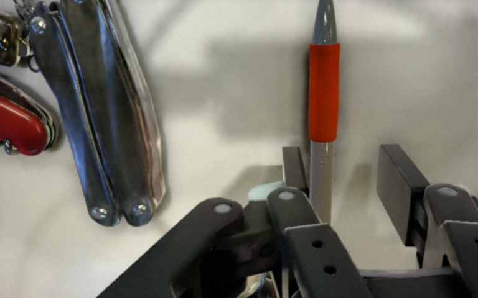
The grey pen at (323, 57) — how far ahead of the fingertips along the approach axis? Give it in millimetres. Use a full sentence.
The forward distance from the fingertips along the approach axis to the grey pen at (323, 57) is 6 millimetres.

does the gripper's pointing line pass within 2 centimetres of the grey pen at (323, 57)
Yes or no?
No.

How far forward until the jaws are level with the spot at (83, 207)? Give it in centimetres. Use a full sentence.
The gripper's remaining advance to be level with the spot at (83, 207) is 1.6 centimetres.

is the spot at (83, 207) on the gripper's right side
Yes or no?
No.

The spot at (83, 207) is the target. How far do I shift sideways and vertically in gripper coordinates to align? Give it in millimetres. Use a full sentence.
To line the gripper up with the spot at (83, 207) in its own frame, it should move 114 millimetres to the left and 31 millimetres down.

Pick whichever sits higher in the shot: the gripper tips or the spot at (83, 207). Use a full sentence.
The gripper tips are higher in the shot.

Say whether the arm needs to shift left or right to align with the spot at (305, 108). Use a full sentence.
In this image, the spot at (305, 108) sits on the gripper's left.

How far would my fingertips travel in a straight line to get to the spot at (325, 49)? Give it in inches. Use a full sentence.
The spot at (325, 49) is located 1.8 inches from the end effector's fingertips.

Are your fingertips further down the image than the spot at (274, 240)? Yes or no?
No.

